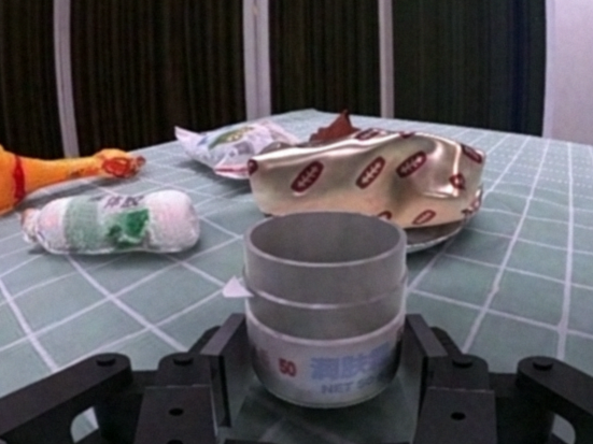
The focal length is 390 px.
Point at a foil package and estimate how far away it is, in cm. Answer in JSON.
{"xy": [282, 174], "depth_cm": 23.0}
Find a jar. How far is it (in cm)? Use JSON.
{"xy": [305, 286], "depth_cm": 9.0}
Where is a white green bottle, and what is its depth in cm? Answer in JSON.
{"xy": [117, 213], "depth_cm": 20.3}
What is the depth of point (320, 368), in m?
0.095
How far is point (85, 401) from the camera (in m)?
0.061
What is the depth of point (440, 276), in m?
0.200
